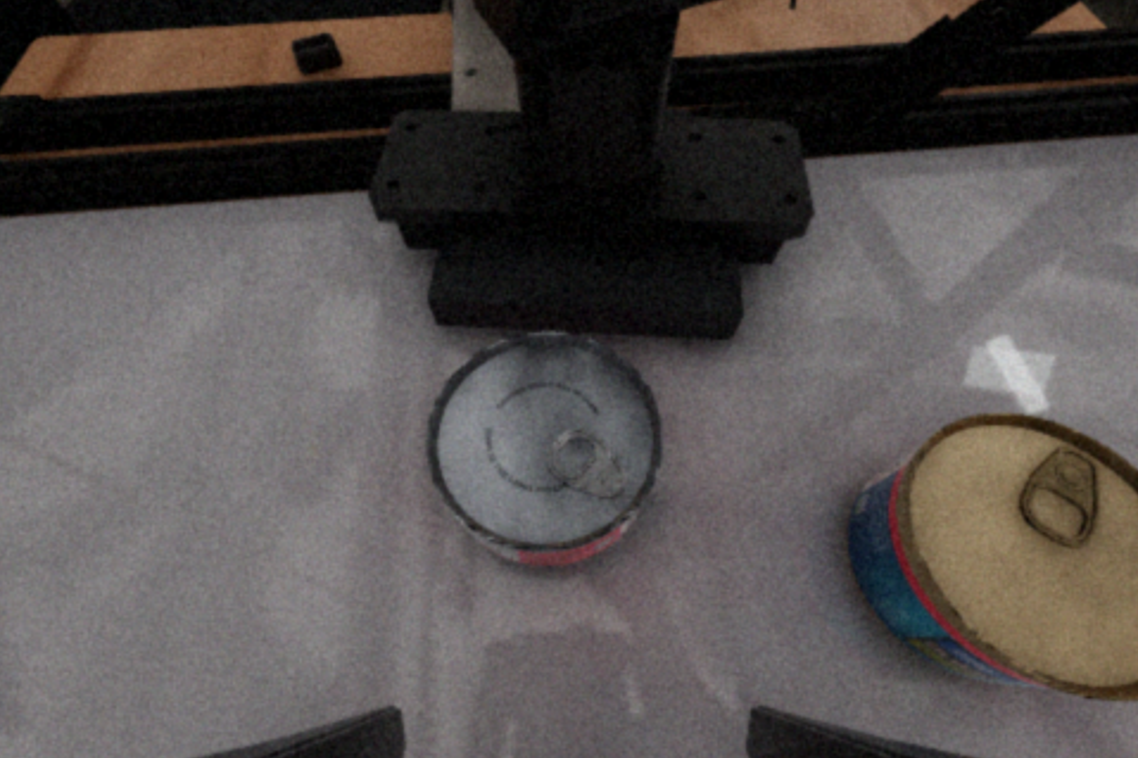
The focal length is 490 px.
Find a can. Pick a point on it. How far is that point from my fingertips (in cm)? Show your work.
Where the fingertips would meet: at (576, 724), depth ~ 10.5 cm
Can: at (564, 554), depth ~ 17.1 cm
Ahead = object depth - fingertip depth = 17.1 - 10.5 = 6.6 cm
Right of the fingertips ~ -0.3 cm
Down from the fingertips ~ -1.6 cm
Straight-line distance = sqrt(ahead**2 + right**2 + down**2) = sqrt(6.6**2 + (-0.3)**2 + (-1.6)**2) = 6.8 cm
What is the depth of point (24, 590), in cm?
18.8
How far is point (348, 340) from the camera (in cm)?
23.7
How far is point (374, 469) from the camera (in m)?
0.21
